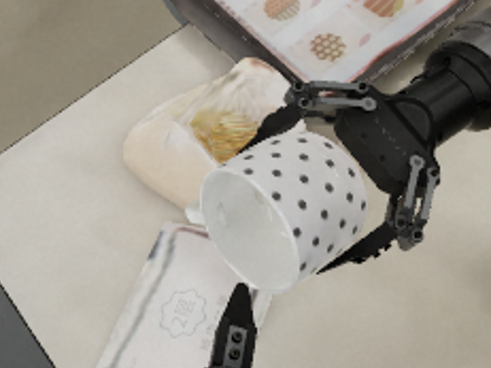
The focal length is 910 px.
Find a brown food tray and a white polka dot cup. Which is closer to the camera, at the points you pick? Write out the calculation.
Brown food tray: pixel (188, 3), depth ~ 100.7 cm
White polka dot cup: pixel (277, 181), depth ~ 56.7 cm
Comparison: 56.7 < 100.7
Closer: white polka dot cup
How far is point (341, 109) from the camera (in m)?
0.656
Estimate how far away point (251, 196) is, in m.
0.652
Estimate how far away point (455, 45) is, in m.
0.668
